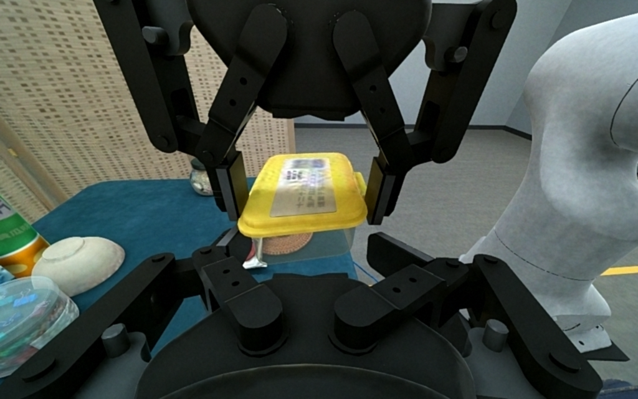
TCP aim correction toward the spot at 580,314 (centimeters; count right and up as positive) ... (35, -16)
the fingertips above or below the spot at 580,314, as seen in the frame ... above
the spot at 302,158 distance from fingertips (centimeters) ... 6
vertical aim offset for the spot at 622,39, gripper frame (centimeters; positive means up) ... 15
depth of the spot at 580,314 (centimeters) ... 27
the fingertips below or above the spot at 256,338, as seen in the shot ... above
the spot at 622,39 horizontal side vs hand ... right
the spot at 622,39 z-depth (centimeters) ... 19
